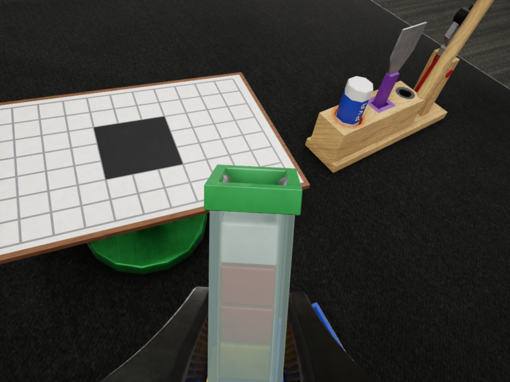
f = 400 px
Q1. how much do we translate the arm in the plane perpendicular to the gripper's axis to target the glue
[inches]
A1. 3.3 to the right, then 1.2 up

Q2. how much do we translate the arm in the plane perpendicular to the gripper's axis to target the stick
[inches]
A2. 6.0 to the right, then 2.8 up

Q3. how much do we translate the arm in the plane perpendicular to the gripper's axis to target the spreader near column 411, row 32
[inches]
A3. 5.3 to the right, then 4.0 up

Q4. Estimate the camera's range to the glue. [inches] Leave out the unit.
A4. 15.3

